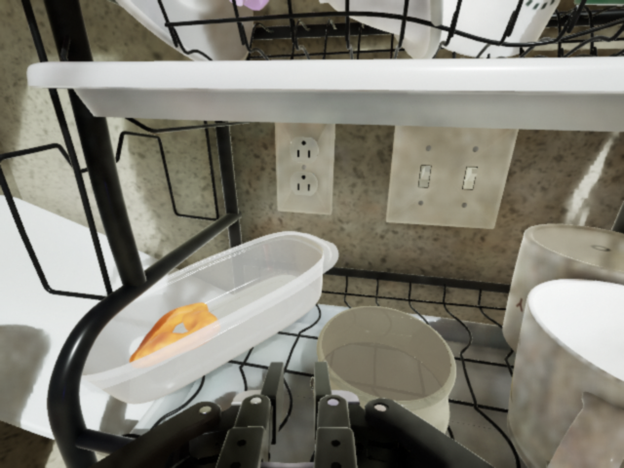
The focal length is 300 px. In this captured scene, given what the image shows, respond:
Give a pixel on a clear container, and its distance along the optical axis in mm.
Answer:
(242, 304), 332 mm

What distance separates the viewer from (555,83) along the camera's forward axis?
3.36 inches

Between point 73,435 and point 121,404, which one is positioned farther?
point 121,404

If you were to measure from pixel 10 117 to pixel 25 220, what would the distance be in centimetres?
14.9

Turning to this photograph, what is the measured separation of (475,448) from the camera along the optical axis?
0.731 ft

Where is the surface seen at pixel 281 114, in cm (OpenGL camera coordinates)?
(-1.2, 4.8, -12.1)

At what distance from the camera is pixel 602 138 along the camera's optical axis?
287 mm

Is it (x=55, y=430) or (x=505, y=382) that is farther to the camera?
(x=505, y=382)

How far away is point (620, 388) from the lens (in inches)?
4.88

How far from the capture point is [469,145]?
308 millimetres

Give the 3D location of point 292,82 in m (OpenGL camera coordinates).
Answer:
(-0.007, 0.050, -0.099)

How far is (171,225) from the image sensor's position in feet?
1.386

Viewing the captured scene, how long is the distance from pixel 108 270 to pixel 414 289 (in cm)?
39.0

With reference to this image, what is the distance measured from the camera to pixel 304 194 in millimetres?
361

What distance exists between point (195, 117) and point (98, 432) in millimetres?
196

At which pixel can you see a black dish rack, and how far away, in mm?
(100,150), 179 mm

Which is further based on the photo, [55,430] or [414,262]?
[414,262]

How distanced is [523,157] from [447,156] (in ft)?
0.243

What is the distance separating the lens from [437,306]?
15.23 inches
